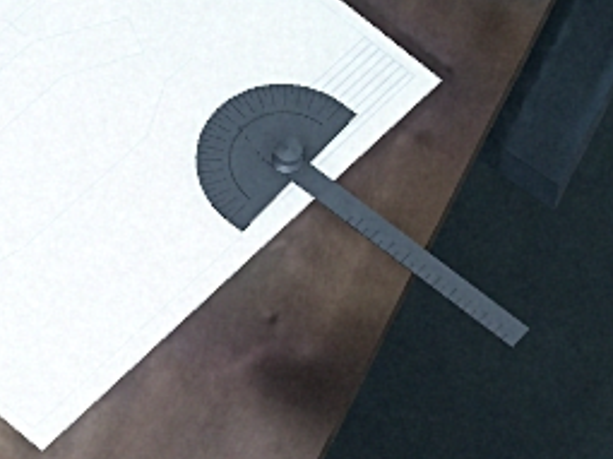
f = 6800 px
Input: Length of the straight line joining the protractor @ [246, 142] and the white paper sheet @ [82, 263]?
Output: 0.11 meters
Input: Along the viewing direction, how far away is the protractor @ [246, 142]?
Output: 3.44 meters
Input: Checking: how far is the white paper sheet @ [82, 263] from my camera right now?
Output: 3.40 meters
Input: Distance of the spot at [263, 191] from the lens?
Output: 3.43 meters
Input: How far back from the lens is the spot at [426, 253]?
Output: 3.42 meters
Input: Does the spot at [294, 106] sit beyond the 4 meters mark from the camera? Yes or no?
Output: no
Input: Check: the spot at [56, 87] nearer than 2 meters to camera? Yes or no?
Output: no
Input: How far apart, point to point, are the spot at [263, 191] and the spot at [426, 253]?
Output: 0.09 meters
